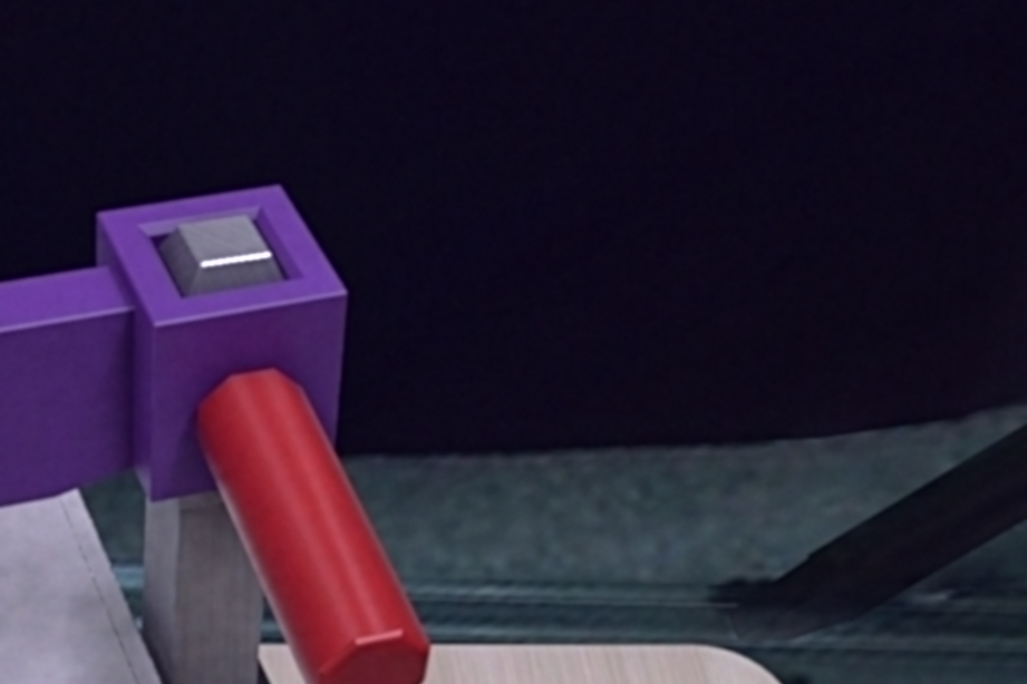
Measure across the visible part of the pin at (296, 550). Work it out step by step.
True size ≈ 1.5 cm
Endpoints: (255, 571), (365, 516)
Size in pixels = √((365 - 255)² + (571 - 516)²) = 123 px
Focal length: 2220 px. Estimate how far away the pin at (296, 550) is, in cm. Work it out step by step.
Depth = focal length · true size / size in pixels = 2220 · 1.5 / 123 = 27.1 cm
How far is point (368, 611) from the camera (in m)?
0.25
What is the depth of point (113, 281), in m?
0.29
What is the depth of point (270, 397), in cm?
28.1
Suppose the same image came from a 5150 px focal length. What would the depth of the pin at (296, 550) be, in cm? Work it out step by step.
Depth = focal length · true size / size in pixels = 5150 · 1.5 / 123 = 62.8 cm
